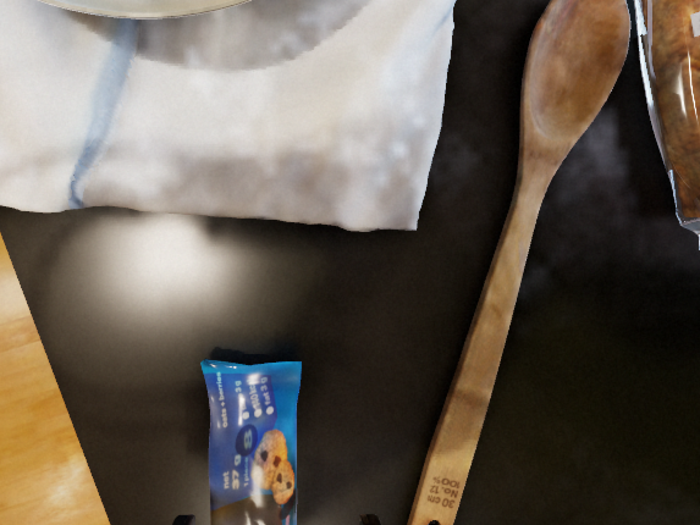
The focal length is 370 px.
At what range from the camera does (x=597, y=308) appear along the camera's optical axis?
0.23m

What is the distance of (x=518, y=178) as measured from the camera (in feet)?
0.67

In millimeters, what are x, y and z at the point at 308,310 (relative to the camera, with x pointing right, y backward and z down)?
(-24, -189, 23)

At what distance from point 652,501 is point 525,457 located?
3.20 inches

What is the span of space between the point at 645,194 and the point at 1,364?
1.19 metres

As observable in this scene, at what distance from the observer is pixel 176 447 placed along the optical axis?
0.595ft

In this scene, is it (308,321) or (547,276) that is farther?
(547,276)

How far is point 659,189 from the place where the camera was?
0.23 m

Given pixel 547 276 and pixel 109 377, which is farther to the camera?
pixel 547 276

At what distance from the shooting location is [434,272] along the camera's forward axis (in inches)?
8.02

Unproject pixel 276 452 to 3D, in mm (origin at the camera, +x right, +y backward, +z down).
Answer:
(-38, -180, 90)

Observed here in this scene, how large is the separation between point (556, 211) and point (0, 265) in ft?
3.57

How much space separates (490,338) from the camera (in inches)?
8.13

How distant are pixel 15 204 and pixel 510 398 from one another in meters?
0.26

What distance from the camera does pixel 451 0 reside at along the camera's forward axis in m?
0.17

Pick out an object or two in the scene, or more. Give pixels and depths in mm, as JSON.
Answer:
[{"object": "blue snack packet", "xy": [249, 510], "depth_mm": 179}, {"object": "wrapped snack bar", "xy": [681, 36], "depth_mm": 197}, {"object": "brown spoon", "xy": [577, 14], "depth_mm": 198}]

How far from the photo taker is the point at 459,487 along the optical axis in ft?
0.70

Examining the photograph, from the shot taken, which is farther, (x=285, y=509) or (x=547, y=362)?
(x=547, y=362)
